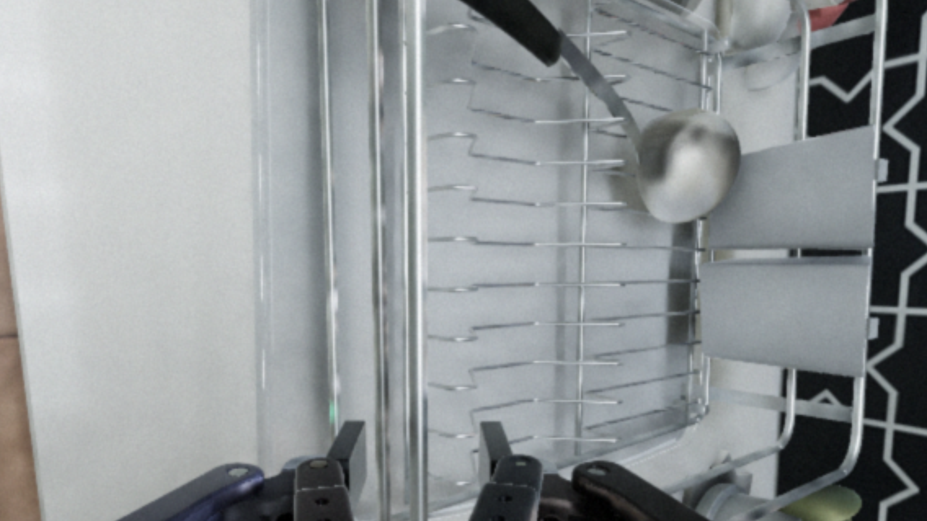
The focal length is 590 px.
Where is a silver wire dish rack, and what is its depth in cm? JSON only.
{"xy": [416, 376], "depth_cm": 19.3}
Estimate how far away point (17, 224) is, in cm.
22.9
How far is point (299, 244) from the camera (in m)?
0.296
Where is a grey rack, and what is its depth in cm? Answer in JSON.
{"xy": [762, 320], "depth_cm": 41.4}
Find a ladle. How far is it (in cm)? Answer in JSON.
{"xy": [686, 169], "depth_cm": 38.0}
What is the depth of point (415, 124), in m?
0.184
